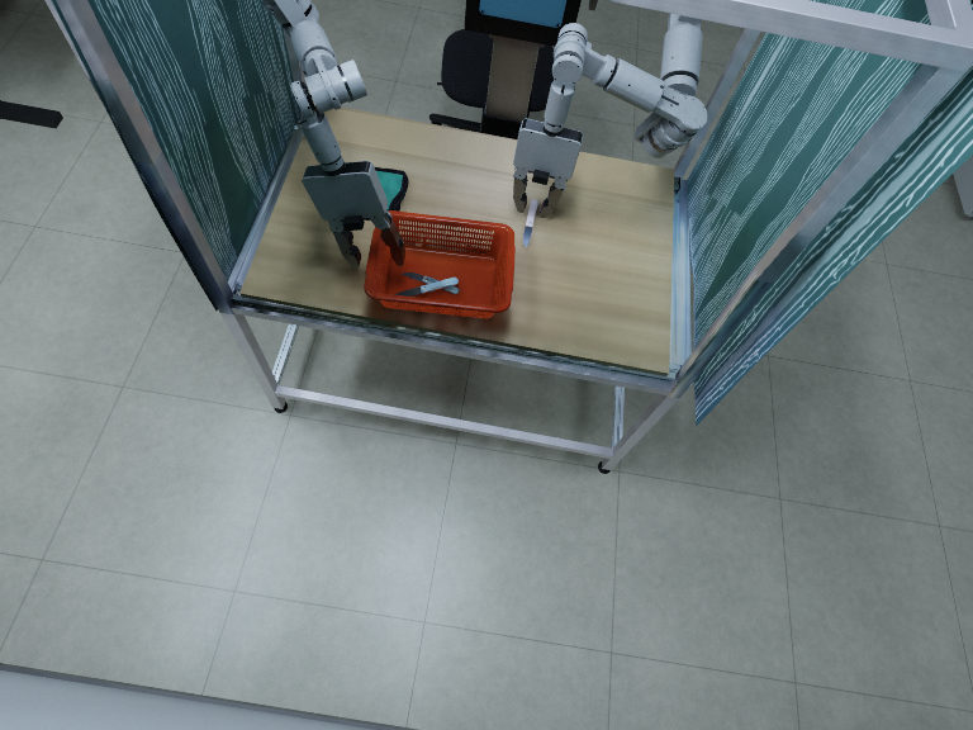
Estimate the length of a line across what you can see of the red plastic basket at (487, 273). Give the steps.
Physical size: about 35.7 cm
Edges: (368, 256), (514, 273)
Size in pixels = sqrt((514 - 368)^2 + (273 - 256)^2) = 147 px
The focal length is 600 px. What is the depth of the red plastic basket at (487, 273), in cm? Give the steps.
Distance from the camera = focal length * physical size / size in pixels = 600 * 35.7 / 147 = 145.7 cm
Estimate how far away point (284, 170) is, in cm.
176.7
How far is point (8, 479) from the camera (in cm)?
197.0
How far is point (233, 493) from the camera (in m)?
2.02
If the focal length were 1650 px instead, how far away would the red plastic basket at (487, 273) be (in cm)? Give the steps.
Distance from the camera = focal length * physical size / size in pixels = 1650 * 35.7 / 147 = 400.7 cm
